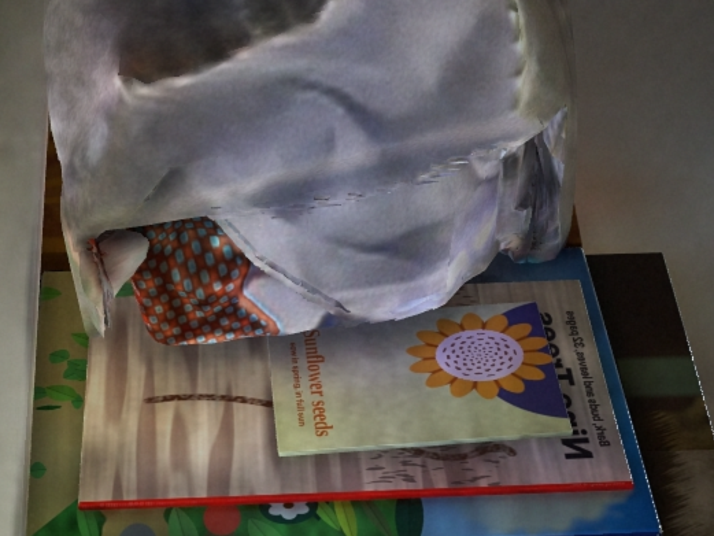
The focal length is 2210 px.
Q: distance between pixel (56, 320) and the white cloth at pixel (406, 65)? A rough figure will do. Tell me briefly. roughly 21cm
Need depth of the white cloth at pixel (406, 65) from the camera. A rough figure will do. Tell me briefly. Somewhere near 92cm.
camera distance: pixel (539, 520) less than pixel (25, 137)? Yes
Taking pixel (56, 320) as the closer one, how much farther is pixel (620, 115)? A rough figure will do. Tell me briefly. The gap is 27cm.
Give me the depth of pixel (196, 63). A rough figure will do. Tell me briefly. About 90cm from the camera.
